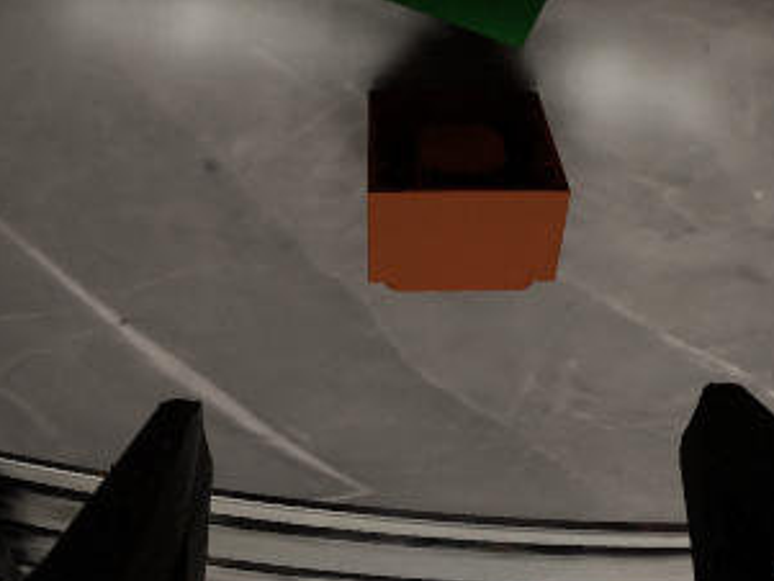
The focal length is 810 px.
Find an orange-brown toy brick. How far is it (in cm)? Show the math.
Location: (487, 178)
Endpoints: (368, 191), (570, 191)
Size in the image = 570 - 368 = 202 px
Physical size: about 3.1 cm
Distance from the camera = focal length * physical size / size in the image = 810 * 3.1 / 202 = 12.4 cm
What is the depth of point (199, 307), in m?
0.185
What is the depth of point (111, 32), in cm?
14.2
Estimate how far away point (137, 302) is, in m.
0.184
